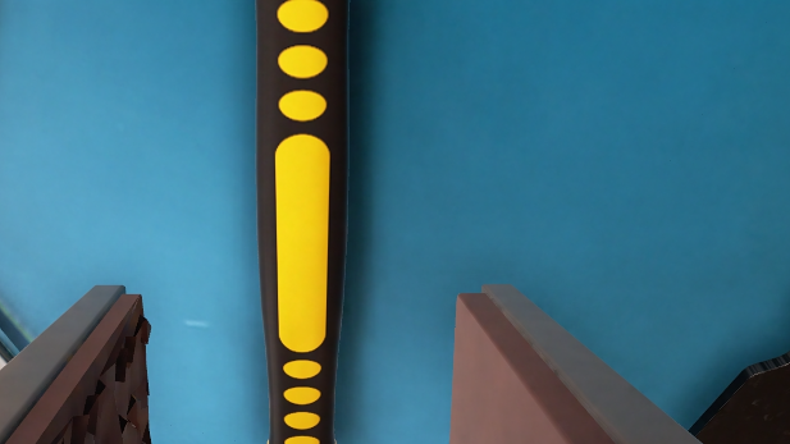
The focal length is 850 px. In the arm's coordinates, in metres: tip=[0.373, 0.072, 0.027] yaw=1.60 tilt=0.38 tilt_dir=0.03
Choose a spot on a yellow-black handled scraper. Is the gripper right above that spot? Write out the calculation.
Yellow-black handled scraper: pixel (293, 339)
Going straight down, the gripper lands at: (303, 296)
Offset right in the image: about -0.001 m
Offset up in the image: about -0.008 m
Image right, in the arm's axes = (cos(yaw), sin(yaw)) = (cos(1.60), sin(1.60)) = (-0.029, 1.000)
Image up, in the arm's axes = (-sin(yaw), cos(yaw)) = (-1.000, -0.029)
Move = offset right * image right + offset up * image up = -0.001 * (-0.029, 1.000) + (-0.008) * (-1.000, -0.029) = (0.008, -0.001) m
Target = tip + move = (0.373, 0.072) + (0.008, -0.001) = (0.381, 0.071) m
Distance to move = sqrt(0.008^2 + (-0.001)^2) = 0.008 m
Lined up (within 0.02 m)? 0.008 < 0.02, so yes
